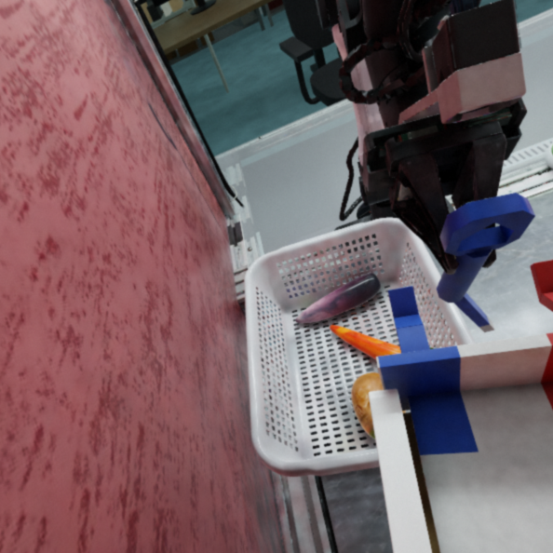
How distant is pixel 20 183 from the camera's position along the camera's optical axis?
0.249 meters

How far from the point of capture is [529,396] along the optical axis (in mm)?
179

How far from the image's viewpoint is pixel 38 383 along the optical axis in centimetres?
20.2

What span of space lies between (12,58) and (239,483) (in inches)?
17.72

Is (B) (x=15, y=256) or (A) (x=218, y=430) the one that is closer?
(B) (x=15, y=256)

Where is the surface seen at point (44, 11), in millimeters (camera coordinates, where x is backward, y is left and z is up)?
(-383, 226, 256)

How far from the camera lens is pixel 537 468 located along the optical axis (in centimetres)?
16.0

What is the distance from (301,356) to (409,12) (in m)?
0.470

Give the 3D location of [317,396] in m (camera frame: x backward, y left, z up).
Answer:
(-0.572, -0.059, -0.174)

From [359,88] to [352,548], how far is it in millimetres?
597

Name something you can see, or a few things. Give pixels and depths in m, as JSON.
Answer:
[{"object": "white plastic basket", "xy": [271, 287], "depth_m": 0.674}, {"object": "eggplant", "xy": [343, 300], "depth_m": 0.639}, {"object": "orange carrot", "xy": [376, 348], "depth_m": 0.568}]

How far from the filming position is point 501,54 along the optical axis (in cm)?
20.5

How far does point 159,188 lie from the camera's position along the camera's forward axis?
0.533 metres

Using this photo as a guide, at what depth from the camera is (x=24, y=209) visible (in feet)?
0.800

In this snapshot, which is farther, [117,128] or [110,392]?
[117,128]

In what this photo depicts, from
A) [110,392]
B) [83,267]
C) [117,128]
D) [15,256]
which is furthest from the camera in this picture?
[117,128]

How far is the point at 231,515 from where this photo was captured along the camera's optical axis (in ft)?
1.248

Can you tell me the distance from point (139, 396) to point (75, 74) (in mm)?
330
